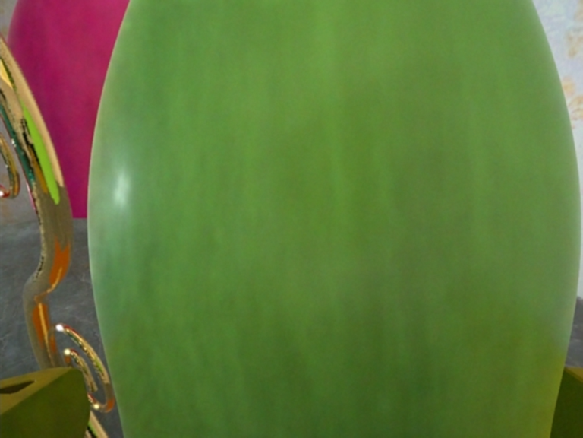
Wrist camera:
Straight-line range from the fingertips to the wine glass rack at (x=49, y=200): 8 centimeters.
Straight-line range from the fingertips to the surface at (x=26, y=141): 9 centimeters.
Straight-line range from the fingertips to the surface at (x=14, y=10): 19 centimeters.
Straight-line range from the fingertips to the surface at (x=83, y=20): 17 centimeters.
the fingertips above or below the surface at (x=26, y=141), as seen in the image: Below.
